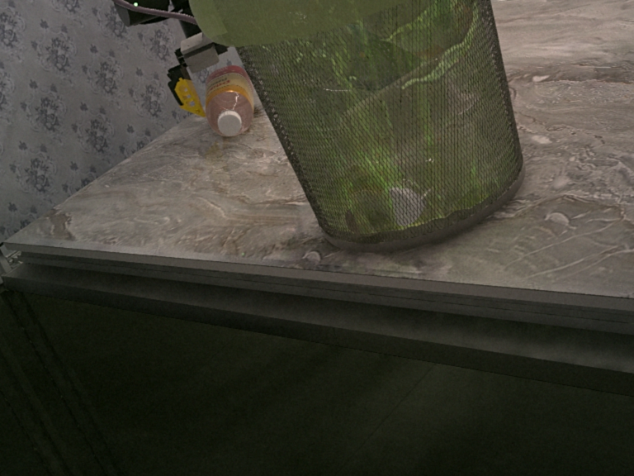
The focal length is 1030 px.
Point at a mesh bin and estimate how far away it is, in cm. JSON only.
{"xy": [449, 229], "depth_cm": 94.3}
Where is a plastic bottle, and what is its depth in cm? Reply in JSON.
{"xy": [226, 80], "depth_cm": 142.9}
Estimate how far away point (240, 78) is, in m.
1.45
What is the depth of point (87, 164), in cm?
152.1
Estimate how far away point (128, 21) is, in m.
1.40
